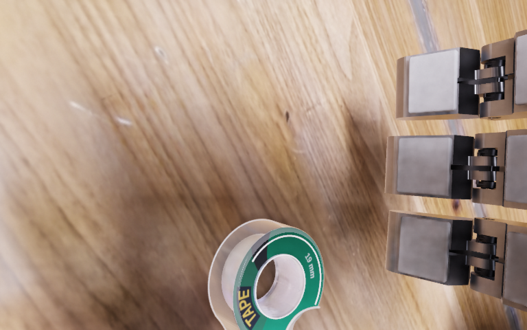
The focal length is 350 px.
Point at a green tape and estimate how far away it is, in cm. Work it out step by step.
Location: (294, 260)
Edges: (208, 274), (324, 274)
Size in the image = 324 − 208 = 116 px
True size ≈ 5.8 cm
Depth = focal length × true size / size in the image = 350 × 5.8 / 116 = 17.5 cm
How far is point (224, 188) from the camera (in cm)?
17.5
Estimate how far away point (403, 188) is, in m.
0.166
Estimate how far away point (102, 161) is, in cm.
14.3
